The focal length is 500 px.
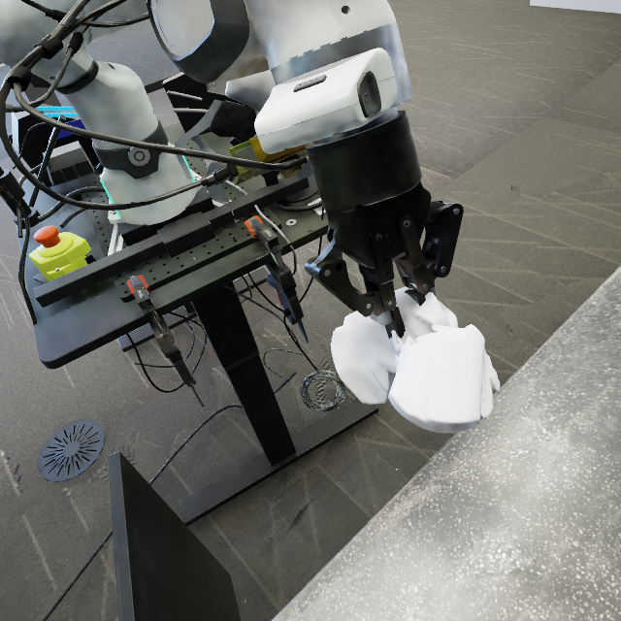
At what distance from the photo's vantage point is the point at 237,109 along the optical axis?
2.603ft

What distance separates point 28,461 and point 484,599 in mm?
1662

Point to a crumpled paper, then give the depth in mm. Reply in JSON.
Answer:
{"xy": [447, 356], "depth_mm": 356}

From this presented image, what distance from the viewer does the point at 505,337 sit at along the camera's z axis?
5.399ft

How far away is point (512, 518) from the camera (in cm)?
43.3

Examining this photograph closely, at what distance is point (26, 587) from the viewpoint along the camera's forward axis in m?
1.350

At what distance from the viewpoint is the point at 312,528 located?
4.331 feet

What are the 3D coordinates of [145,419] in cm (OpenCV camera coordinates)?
(-55.4, 36.5, 167.9)

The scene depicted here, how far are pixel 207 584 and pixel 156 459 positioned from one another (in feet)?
2.187

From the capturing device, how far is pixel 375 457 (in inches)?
56.29

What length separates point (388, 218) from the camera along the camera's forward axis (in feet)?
1.226

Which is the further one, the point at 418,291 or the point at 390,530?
the point at 390,530

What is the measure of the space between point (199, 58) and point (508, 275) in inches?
66.85

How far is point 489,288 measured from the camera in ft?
5.945

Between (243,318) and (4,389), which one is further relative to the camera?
(4,389)

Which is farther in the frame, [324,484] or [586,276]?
[586,276]

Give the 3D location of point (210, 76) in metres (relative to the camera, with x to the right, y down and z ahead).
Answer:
(-0.074, -0.172, 0.369)

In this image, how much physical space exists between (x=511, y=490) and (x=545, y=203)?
1932 mm
